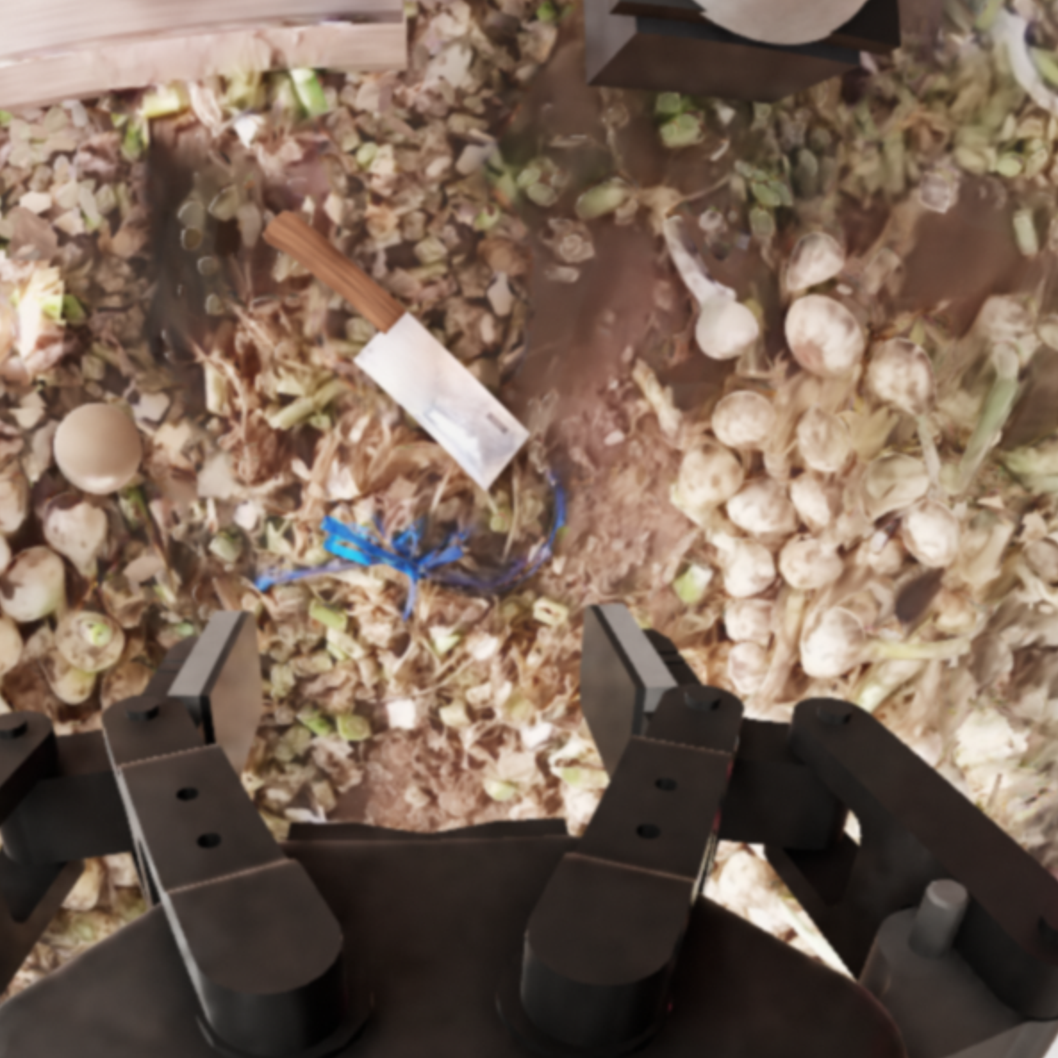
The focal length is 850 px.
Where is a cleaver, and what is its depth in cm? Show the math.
Pixel: (402, 345)
Opposite edges: (268, 225), (508, 462)
Apparent size = √((508 − 268)² + (462 − 225)²) = 337 px
Physical size ≈ 22.7 cm
Distance from the camera = focal length × physical size / apparent size = 850 × 22.7 / 337 = 57.3 cm
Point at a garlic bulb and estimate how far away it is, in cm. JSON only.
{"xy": [734, 416], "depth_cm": 53.7}
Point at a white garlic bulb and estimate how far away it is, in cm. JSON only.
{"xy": [718, 307], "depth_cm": 53.5}
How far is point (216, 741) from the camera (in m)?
0.12
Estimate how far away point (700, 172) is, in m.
0.55
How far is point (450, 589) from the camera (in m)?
0.61
